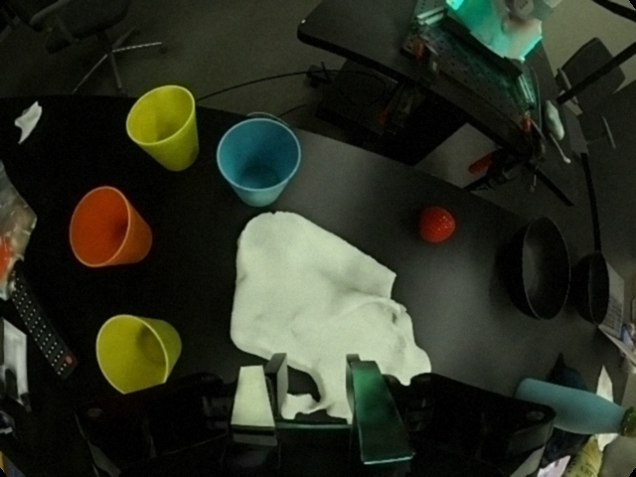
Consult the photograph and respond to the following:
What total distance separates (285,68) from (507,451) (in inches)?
60.10

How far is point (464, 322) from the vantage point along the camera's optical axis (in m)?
0.345

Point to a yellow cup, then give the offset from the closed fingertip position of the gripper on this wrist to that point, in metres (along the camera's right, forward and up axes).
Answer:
(161, 138), offset (-0.201, 0.154, 0.203)

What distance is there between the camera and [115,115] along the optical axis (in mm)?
298

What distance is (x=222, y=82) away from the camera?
3.713 ft

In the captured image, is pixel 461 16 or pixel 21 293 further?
pixel 461 16

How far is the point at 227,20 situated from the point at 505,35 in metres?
1.643

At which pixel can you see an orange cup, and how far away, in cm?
[120,232], 27.3 cm

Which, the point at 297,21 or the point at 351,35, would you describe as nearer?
the point at 351,35

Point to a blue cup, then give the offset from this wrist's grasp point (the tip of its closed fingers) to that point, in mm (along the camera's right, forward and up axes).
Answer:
(248, 164), offset (-82, 174, 164)

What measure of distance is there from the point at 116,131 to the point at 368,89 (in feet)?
3.427

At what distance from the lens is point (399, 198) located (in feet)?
1.175

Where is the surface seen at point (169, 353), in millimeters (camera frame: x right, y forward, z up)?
(-134, 204, -104)

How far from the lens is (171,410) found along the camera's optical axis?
0.067 m

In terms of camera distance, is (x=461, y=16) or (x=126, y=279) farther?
(x=461, y=16)

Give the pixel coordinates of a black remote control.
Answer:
(54, 347)

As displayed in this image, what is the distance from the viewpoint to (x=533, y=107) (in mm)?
354

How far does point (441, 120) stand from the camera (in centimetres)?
45.8

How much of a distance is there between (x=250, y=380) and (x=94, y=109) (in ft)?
1.544

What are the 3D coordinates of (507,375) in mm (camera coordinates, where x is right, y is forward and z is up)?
(329, 347, -238)

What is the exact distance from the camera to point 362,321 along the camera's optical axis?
28.6cm
